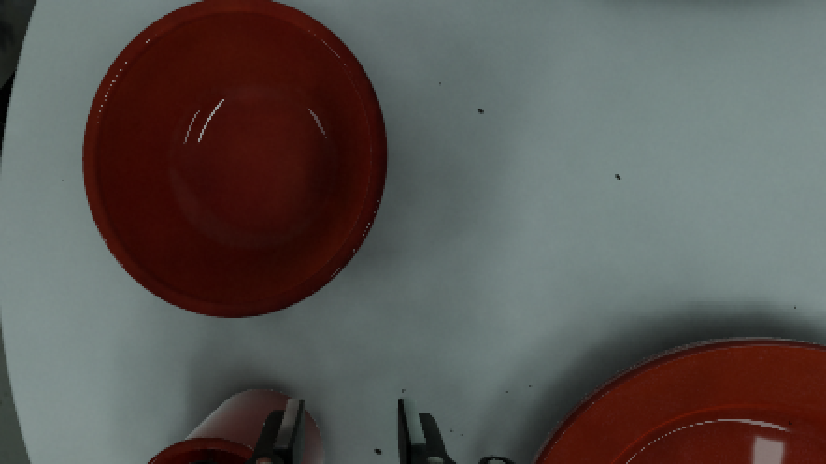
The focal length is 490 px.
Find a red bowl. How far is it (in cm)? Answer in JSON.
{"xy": [202, 197], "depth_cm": 31.5}
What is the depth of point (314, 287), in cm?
24.9
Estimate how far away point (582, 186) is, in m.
0.291
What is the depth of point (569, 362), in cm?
29.2
